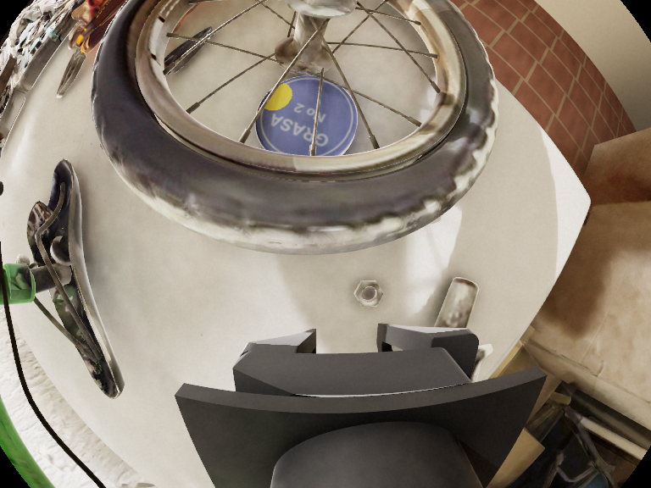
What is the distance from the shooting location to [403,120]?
0.186 meters

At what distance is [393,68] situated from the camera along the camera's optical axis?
0.604ft

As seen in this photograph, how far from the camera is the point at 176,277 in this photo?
19.3cm

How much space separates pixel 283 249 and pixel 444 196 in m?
0.085

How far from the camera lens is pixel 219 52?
0.184 metres

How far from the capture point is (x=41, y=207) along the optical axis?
0.178m

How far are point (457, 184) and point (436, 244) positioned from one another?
72mm

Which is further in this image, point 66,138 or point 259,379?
point 66,138

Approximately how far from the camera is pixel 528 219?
0.618 ft

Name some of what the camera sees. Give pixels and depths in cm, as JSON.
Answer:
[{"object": "metal nut", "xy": [370, 303], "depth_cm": 18.4}]

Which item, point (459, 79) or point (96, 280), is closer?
point (459, 79)

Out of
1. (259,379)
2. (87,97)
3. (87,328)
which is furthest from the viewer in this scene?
(87,97)

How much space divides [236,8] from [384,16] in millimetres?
149

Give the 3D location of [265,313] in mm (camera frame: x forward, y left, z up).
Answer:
(193, 46, -53)

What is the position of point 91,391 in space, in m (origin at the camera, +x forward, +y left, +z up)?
(0.201, 0.297, -0.187)

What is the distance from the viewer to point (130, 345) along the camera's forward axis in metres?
0.197

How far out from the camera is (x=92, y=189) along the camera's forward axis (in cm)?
19.1

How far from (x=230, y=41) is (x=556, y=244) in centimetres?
36.7
